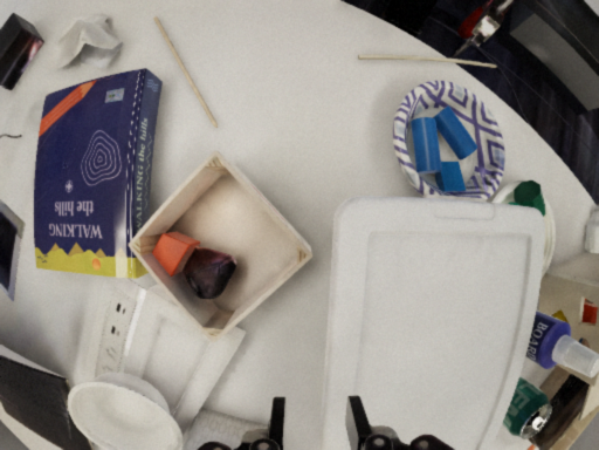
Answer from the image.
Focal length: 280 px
(1) How far apart, point to point, are the blue block at 451,170 and the white bowl at 102,402?
Solution: 54.9 cm
(2) Please tell me the depth of the wooden box at 255,236 as seen from the camera.
Solution: 30.5 cm
(3) Which one is less deep in the scene, pixel 390,288 or the blue cylinder at 454,128?
Solution: Pixel 390,288
(4) Between pixel 332,315 and the wooden box at 255,236, how far is it?
Solution: 14.2 cm
(5) Is the blue block at 451,170 nearer to the point the photo was taken from than pixel 518,284?
Solution: No
